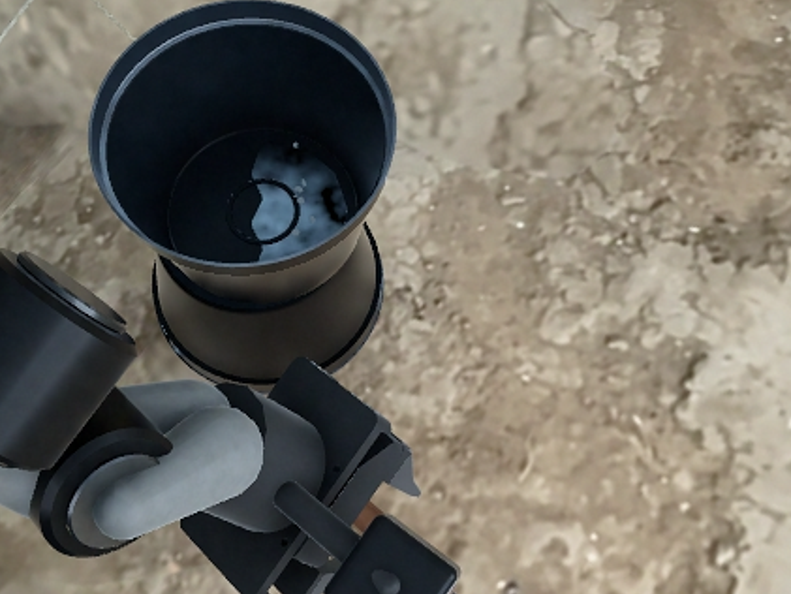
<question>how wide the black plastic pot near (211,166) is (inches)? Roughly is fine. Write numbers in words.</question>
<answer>Six inches.</answer>
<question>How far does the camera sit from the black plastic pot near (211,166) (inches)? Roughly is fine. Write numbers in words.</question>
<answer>Twenty-three inches.</answer>
